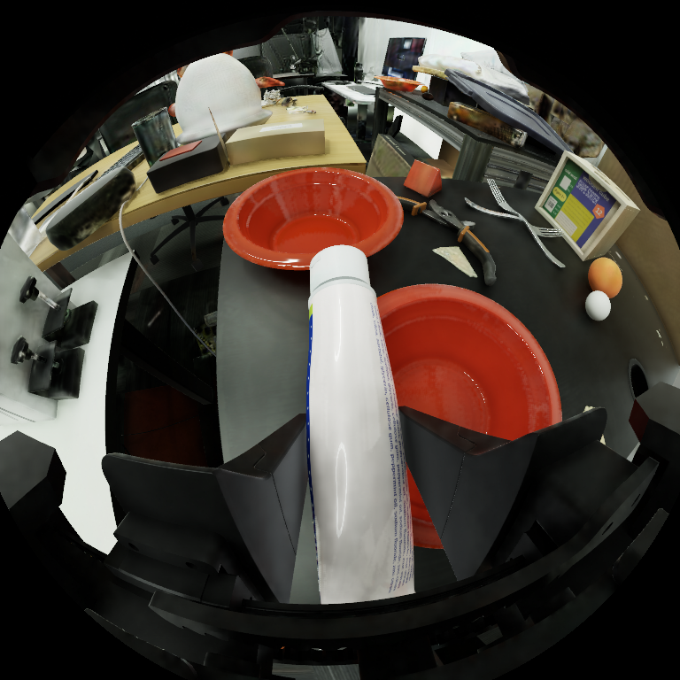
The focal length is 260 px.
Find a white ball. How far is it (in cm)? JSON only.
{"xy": [598, 305], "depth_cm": 20.5}
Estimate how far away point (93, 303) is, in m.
0.320
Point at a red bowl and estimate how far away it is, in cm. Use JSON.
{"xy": [299, 222], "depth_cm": 28.0}
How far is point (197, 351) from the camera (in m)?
0.994
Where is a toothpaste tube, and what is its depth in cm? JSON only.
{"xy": [352, 372], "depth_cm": 8.7}
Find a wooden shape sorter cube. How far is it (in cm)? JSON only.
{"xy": [573, 189], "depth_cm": 24.9}
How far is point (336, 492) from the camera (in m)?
0.070
